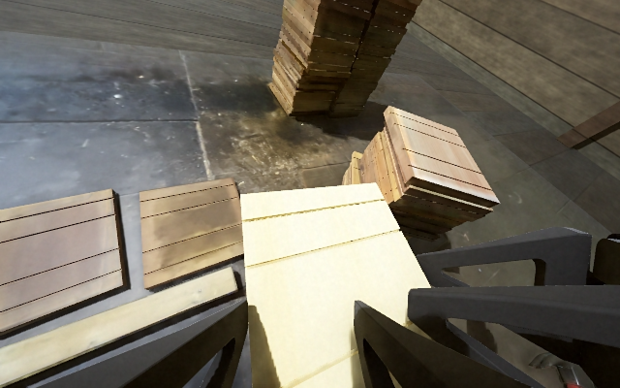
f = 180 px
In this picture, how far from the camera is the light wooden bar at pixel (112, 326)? 0.181 m
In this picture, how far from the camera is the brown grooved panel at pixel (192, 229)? 0.256 m
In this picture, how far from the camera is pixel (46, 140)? 0.274 m
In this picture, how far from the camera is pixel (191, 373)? 0.046 m
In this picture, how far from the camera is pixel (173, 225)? 0.251 m
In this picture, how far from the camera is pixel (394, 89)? 0.828 m
